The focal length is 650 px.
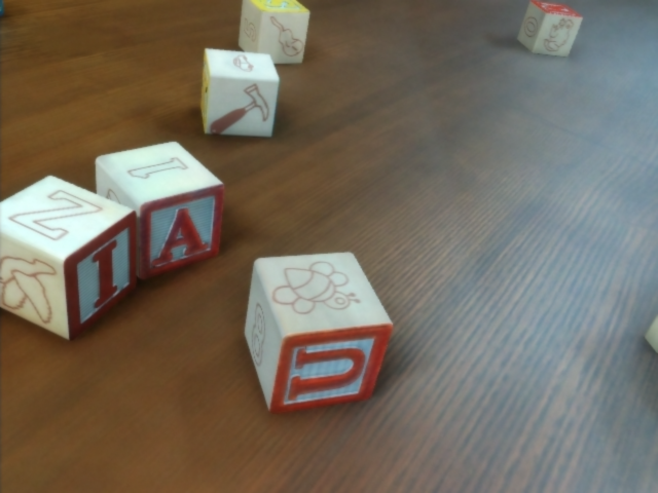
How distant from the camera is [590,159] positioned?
1.127 ft

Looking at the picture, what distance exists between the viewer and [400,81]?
387 millimetres

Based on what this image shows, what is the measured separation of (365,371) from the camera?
0.17 m

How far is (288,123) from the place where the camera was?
0.32 meters

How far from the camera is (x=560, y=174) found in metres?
0.32

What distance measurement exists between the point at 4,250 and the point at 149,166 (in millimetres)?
52

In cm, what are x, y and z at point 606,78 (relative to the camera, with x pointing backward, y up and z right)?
(-46.2, 11.9, 19.6)

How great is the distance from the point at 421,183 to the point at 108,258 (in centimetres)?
15.2

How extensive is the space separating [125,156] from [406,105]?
19.2 cm

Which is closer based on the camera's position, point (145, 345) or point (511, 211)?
point (145, 345)

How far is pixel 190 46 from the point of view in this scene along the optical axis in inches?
14.71

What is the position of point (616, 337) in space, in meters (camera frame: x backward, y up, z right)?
(-0.226, -0.031, 0.099)

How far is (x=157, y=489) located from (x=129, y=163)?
10.2cm

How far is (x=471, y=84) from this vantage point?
1.325 feet

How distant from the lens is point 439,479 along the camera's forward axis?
0.17 meters

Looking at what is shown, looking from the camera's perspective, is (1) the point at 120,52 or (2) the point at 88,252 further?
(1) the point at 120,52

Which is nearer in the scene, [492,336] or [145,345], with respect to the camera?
[145,345]
